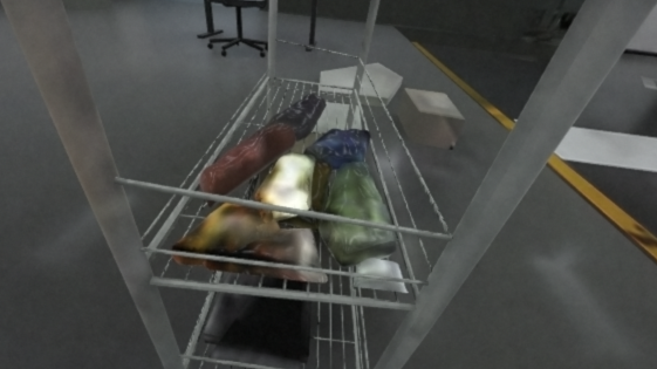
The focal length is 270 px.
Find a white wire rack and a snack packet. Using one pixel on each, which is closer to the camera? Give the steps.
White wire rack: at (584, 67), depth ≈ 12.0 cm
Snack packet: at (254, 161), depth ≈ 35.3 cm
Comparison: 12.0 < 35.3
Closer: white wire rack
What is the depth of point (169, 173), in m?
1.025
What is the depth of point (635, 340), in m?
0.656
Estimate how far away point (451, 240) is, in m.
0.199
